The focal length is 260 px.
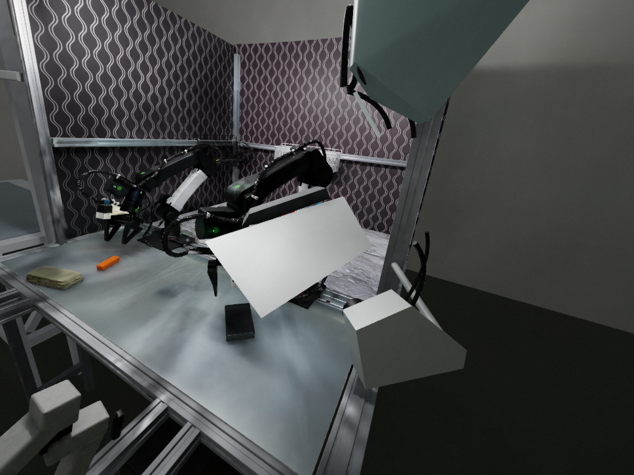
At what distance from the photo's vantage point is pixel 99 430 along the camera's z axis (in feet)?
0.96

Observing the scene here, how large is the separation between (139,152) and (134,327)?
884mm

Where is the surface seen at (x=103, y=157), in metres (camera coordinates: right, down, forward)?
(-0.894, -0.336, 0.964)

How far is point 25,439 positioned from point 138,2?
141.2cm

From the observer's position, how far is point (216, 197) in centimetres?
166.9

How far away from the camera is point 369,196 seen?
1484 millimetres

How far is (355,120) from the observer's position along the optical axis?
1.39 m

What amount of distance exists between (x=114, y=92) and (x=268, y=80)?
0.87 meters

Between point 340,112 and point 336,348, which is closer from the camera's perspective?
point 336,348

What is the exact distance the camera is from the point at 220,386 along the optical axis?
511mm

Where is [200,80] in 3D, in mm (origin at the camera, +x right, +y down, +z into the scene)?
(-638, -863, 1285)

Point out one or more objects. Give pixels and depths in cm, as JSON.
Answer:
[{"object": "black rectangular box", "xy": [241, 326], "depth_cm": 63.5}, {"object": "folded beige cloth", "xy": [48, 275], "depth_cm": 68.2}]

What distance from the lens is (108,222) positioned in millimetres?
830

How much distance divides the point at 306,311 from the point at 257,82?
146.9 cm

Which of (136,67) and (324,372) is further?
(136,67)

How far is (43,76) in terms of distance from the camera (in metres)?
0.73

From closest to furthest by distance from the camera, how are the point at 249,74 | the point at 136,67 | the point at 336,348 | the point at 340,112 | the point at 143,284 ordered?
the point at 336,348 < the point at 143,284 < the point at 136,67 < the point at 340,112 < the point at 249,74

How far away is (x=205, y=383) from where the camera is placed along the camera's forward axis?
20.09 inches
